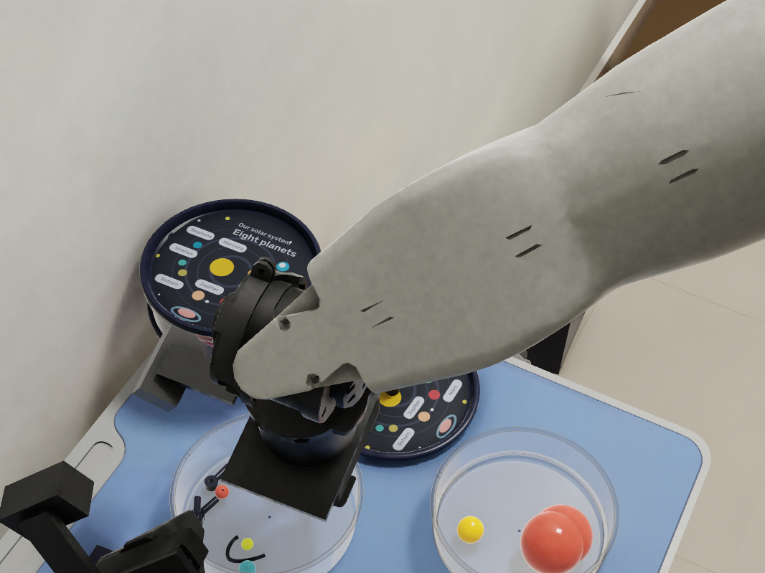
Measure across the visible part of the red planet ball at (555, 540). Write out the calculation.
Actual size ≈ 4.9 cm
Endpoints: (526, 562), (586, 517)
Size in the image = √((586 − 526)² + (562 − 517)²) = 75 px
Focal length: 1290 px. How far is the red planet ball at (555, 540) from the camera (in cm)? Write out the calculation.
Distance = focal length × actual size ÷ size in the image = 1290 × 4.9 ÷ 75 = 84.3 cm
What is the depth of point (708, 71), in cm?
54.3
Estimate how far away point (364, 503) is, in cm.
87.6
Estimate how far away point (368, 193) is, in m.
1.33
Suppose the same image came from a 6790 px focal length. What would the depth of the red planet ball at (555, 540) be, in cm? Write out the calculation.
Distance = focal length × actual size ÷ size in the image = 6790 × 4.9 ÷ 75 = 443.6 cm
